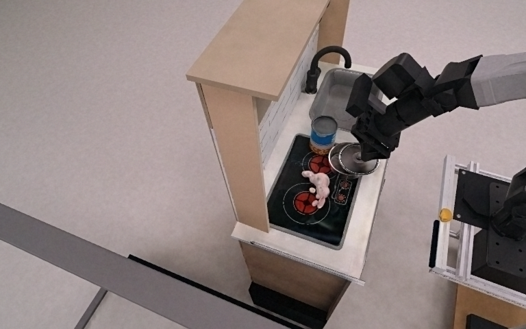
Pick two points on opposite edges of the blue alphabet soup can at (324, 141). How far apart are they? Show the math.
Physical size ≈ 5.8 cm
Edge pixels: (310, 140), (334, 143)
Size in pixels = √((334 − 310)² + (143 − 140)²) = 24 px
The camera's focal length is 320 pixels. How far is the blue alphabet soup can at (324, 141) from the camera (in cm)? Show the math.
Depth = focal length × physical size / size in pixels = 320 × 5.8 / 24 = 77.3 cm
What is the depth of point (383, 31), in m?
2.219
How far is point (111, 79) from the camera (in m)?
2.096
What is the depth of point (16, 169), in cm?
171.5
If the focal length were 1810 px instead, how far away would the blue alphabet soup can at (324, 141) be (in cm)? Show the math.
Depth = focal length × physical size / size in pixels = 1810 × 5.8 / 24 = 437.4 cm
